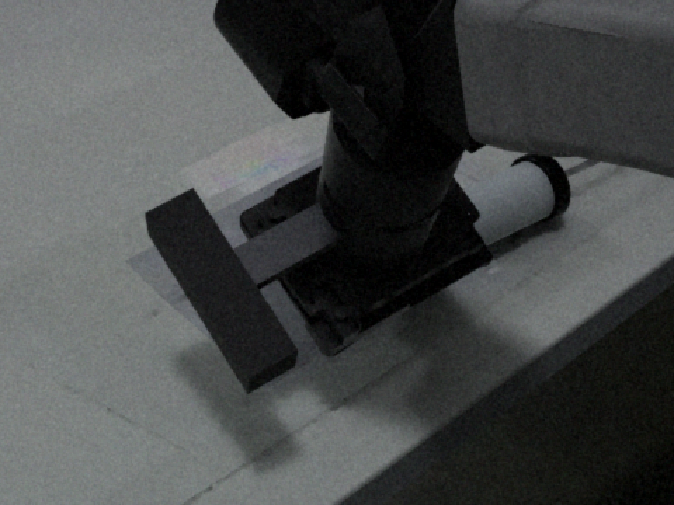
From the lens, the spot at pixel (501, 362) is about 61 centimetres away.
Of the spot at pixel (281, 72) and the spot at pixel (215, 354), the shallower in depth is the spot at pixel (281, 72).
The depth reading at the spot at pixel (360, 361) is 61 centimetres.
